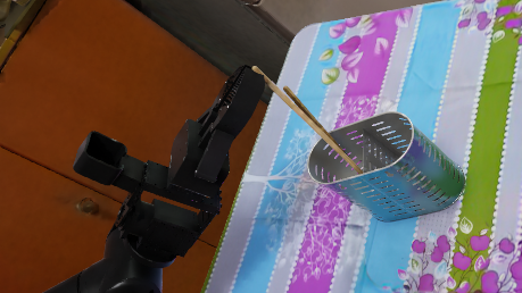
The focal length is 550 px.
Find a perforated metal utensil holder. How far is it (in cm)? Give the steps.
Pixel: (405, 186)
Endpoints: (338, 128), (429, 214)
Span in the image = sqrt((429 - 338)^2 + (214 - 128)^2) = 125 px
Real span ≈ 16.2 cm
Distance from the camera = focal length * real span / span in the image = 550 * 16.2 / 125 = 71.3 cm
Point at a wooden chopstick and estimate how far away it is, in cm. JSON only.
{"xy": [295, 108], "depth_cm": 62.6}
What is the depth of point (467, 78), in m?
0.786
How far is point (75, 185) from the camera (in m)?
1.183
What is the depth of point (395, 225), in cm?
74.1
